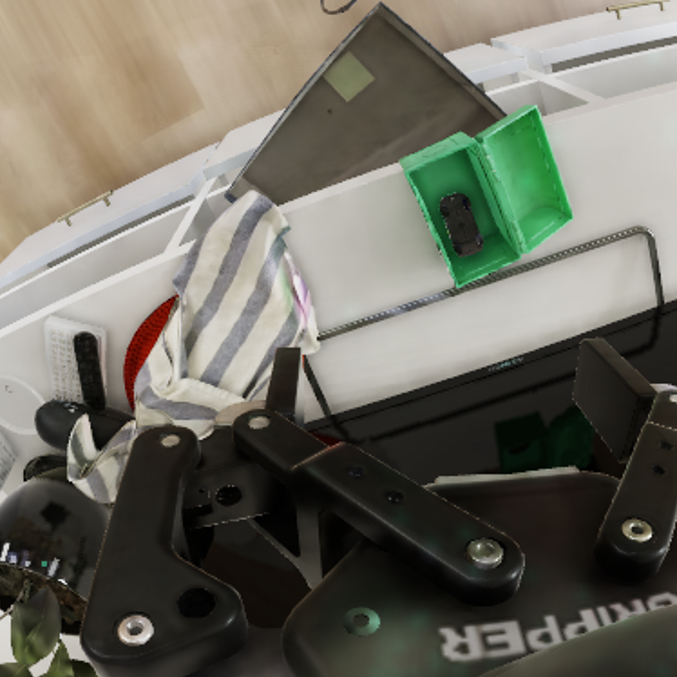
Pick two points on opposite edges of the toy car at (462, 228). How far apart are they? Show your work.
Physical span ≈ 7.0 cm
Opposite edges: (450, 193), (471, 255)
Apparent span = √((471 − 450)² + (255 − 193)²) = 65 px
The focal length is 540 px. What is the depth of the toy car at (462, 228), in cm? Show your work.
Distance = focal length × physical span / apparent span = 540 × 7.0 / 65 = 58.2 cm
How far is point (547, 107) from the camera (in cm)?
68.9
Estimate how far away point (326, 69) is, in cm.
67.6
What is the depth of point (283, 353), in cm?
14.9
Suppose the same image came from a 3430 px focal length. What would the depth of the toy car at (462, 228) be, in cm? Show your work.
Distance = focal length × physical span / apparent span = 3430 × 7.0 / 65 = 369.4 cm
